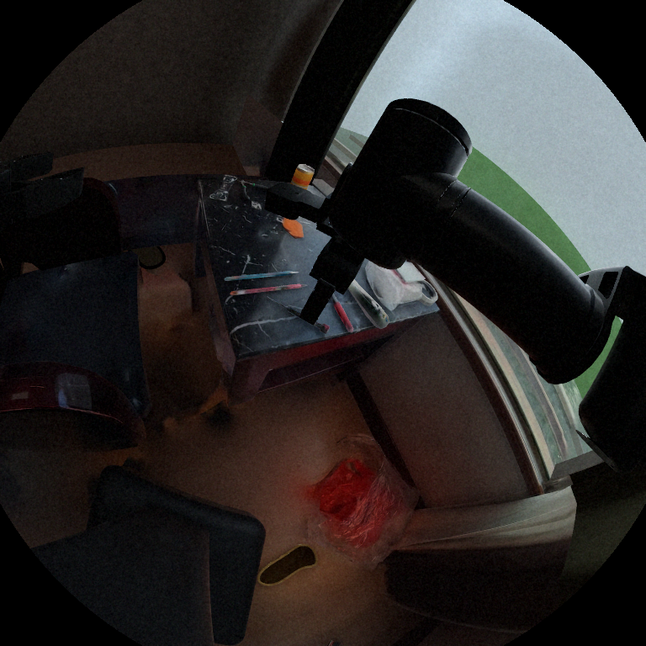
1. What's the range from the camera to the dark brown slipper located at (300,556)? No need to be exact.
63 centimetres
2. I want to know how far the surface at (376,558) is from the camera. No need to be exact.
59 centimetres
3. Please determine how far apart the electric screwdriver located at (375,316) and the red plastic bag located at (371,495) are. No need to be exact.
57 centimetres
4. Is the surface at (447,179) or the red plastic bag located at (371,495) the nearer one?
the surface at (447,179)
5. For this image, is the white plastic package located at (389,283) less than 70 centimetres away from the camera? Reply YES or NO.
YES
